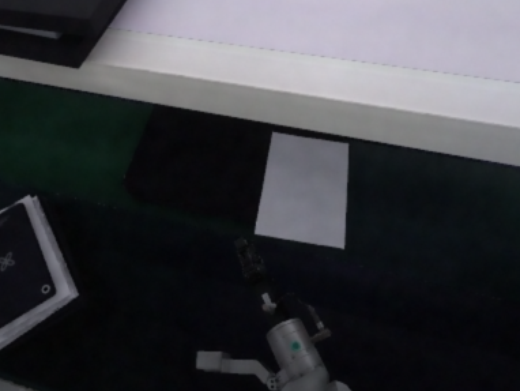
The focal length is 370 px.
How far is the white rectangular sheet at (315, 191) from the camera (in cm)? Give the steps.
Actual span: about 16.0 cm
Edges: (264, 183), (346, 196)
Span in the image = sqrt((346 - 264)^2 + (196 - 183)^2) = 83 px
Depth = focal length * actual span / span in the image = 370 * 16.0 / 83 = 71.3 cm
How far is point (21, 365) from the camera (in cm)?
68.0
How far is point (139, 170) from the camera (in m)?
0.78
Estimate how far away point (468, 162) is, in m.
0.81
